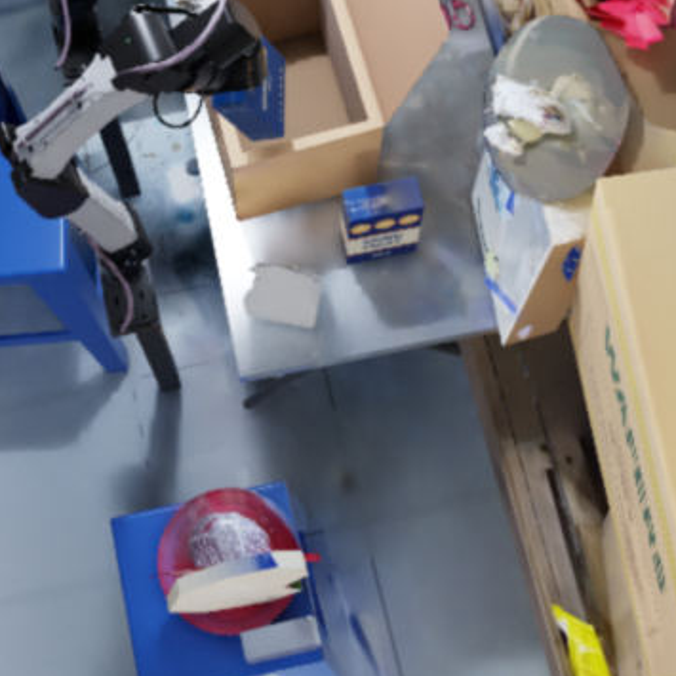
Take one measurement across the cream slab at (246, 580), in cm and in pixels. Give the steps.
Actual span ≈ 20.4 cm
Endpoints: (168, 594), (306, 570)
Span in the image = sqrt((306 - 168)^2 + (594 - 570)^2) = 140 px
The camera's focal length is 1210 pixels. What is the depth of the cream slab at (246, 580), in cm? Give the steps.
Distance = focal length * actual span / span in the image = 1210 * 20.4 / 140 = 176.3 cm
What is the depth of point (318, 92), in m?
1.992
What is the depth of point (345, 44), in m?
1.799
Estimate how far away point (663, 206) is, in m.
1.232
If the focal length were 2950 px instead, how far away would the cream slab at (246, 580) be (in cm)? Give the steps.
Distance = focal length * actual span / span in the image = 2950 * 20.4 / 140 = 429.9 cm
